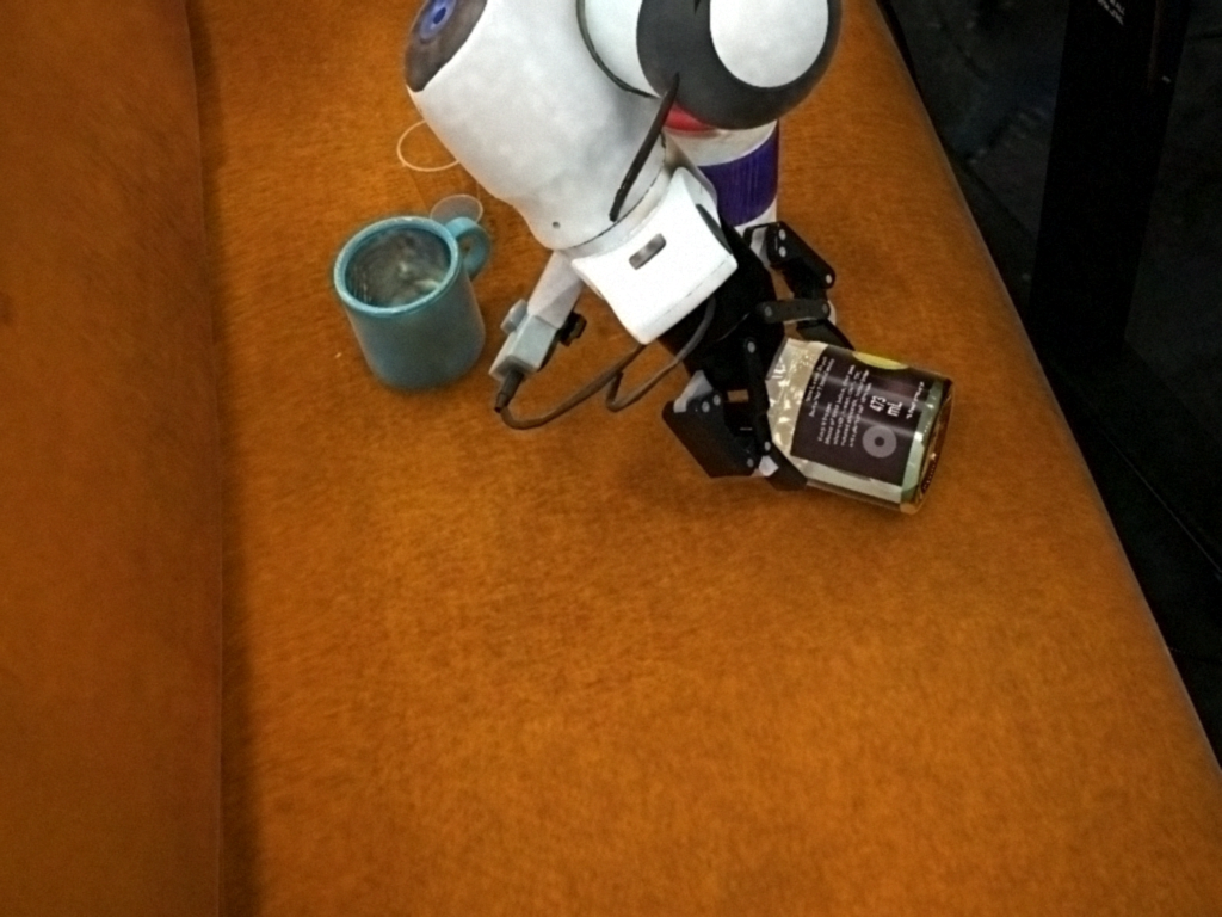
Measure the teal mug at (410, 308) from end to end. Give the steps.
Real size ≈ 11.3 cm
Edge pixels: (409, 390), (413, 216)
Size in the image = sqrt((413 - 409)^2 + (390 - 216)^2) = 174 px
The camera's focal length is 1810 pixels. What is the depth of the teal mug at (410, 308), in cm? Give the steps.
Depth = focal length * real size / size in the image = 1810 * 11.3 / 174 = 117.5 cm
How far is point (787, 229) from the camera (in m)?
1.054
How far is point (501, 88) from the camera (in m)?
0.882
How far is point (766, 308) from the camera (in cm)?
103.1
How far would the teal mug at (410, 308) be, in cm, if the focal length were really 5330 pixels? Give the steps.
Depth = focal length * real size / size in the image = 5330 * 11.3 / 174 = 346.1 cm
